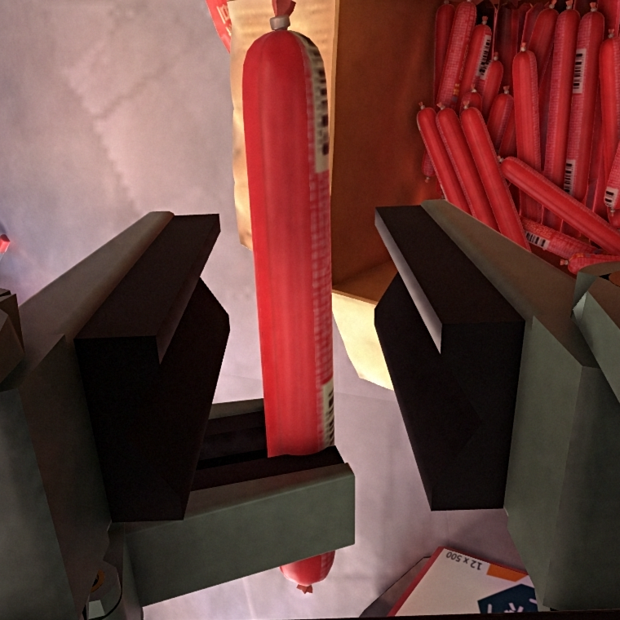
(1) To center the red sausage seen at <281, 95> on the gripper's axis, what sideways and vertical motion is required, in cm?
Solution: Left 0.3 cm, then up 2.8 cm
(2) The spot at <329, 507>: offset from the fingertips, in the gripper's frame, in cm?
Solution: Right 0.7 cm, then down 6.2 cm, then forward 1.4 cm
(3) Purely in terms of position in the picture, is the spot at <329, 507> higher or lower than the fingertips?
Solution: Lower
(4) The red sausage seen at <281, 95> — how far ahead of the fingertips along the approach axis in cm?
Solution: Approx. 2.4 cm
